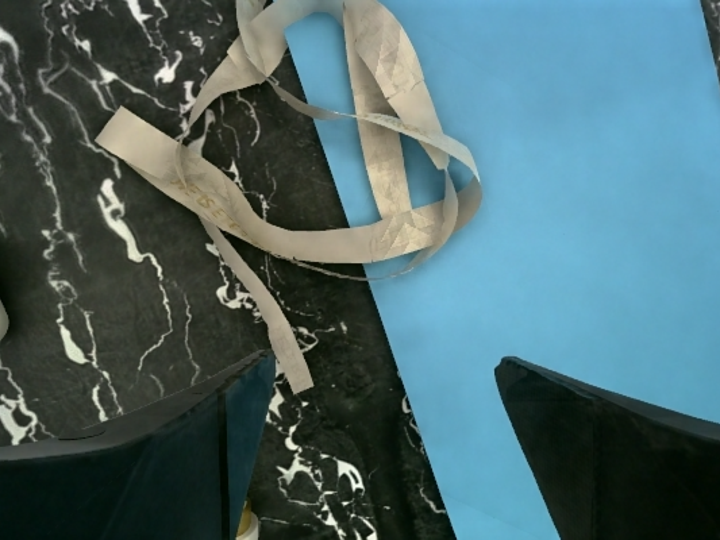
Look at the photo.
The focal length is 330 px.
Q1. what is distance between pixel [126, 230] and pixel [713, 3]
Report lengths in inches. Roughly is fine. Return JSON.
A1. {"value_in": 16}

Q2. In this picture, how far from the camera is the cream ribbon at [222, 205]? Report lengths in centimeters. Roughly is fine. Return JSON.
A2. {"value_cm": 20}

